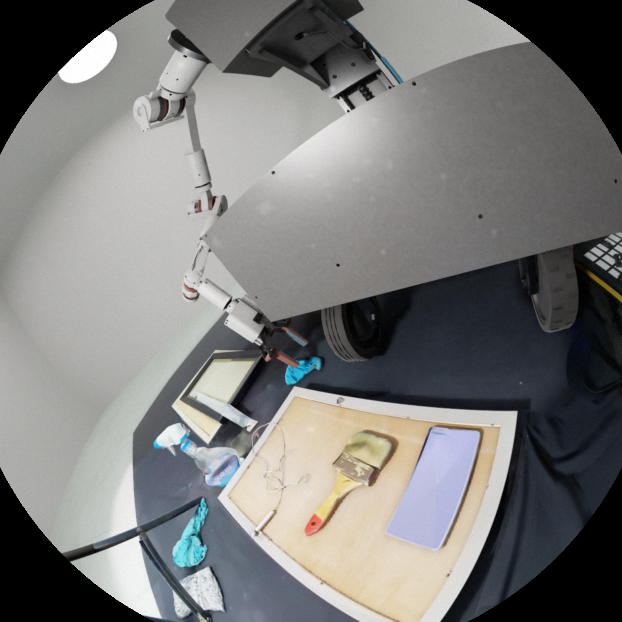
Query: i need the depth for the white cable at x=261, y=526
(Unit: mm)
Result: 259 mm.
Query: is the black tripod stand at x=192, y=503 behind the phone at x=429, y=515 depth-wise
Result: Yes.
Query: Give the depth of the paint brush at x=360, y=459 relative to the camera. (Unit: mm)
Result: 277 mm.
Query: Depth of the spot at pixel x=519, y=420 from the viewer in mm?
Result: 211 mm.
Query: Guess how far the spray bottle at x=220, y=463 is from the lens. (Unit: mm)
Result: 404 mm.
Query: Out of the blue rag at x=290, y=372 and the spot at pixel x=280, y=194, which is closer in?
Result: The spot at pixel x=280, y=194.
